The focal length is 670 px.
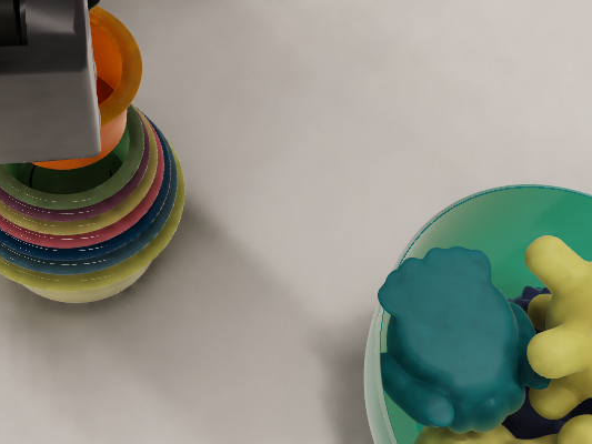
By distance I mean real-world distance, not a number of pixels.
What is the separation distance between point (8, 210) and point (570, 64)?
34.1 centimetres

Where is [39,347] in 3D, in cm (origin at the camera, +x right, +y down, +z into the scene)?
(-10.7, 5.3, 28.2)

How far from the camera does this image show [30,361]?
279mm

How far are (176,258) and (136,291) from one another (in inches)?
0.94

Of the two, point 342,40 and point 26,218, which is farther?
point 342,40

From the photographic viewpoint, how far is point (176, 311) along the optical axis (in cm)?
30.1

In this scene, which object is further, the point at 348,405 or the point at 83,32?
the point at 348,405

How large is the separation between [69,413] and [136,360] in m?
0.033

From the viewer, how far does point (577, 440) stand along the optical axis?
0.210m

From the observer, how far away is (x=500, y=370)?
213 mm

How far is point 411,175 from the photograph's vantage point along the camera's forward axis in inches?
14.12

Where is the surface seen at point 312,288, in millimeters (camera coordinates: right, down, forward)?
(8, 31, 320)

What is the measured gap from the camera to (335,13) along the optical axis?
1.297 feet

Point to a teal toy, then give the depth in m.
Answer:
(487, 367), 0.214 m

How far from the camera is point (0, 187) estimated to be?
22.6cm

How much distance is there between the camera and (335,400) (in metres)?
0.300

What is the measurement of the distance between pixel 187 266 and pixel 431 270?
12.5 centimetres

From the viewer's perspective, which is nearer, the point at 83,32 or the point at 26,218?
the point at 83,32
